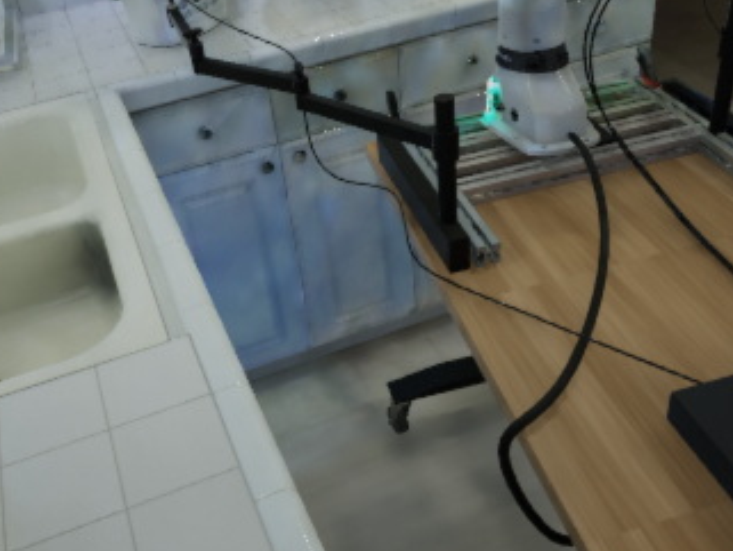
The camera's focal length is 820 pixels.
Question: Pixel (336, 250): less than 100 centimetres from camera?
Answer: No.

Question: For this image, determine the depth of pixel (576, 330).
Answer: 110 centimetres.

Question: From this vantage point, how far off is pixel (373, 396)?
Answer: 215 centimetres.

